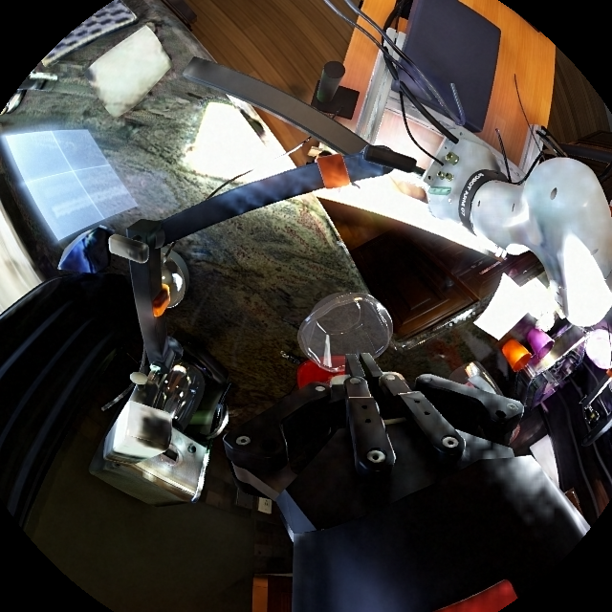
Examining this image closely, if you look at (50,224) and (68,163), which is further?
(50,224)

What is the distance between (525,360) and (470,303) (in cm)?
29.2

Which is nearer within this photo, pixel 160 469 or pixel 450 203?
pixel 160 469

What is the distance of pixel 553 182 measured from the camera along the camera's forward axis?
0.408 ft

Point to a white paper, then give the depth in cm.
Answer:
(498, 320), 55.3 cm

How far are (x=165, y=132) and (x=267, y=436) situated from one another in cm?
49.2

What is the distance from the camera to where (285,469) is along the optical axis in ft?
0.239

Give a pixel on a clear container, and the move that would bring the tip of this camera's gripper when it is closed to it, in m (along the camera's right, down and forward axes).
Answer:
(322, 329), offset (0.003, 0.010, 0.383)

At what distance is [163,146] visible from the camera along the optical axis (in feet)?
1.096

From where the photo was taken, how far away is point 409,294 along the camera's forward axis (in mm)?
770

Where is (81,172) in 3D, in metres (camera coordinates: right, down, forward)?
(-0.488, -0.291, 0.327)

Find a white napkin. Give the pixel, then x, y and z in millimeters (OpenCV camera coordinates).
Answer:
[120,97], at (-358, -402, 258)

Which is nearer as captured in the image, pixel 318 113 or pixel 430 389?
pixel 430 389

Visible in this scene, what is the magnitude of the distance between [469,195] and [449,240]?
0.613 meters

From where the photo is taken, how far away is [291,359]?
0.573 meters

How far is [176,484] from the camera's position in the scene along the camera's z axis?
0.322 meters

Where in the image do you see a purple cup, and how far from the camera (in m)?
[543,348], 0.555 m

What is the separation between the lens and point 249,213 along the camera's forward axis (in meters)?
0.414

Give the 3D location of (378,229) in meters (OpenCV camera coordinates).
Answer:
(0.411, -0.438, 1.332)

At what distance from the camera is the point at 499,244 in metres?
0.296

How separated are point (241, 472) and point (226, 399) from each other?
68.6cm
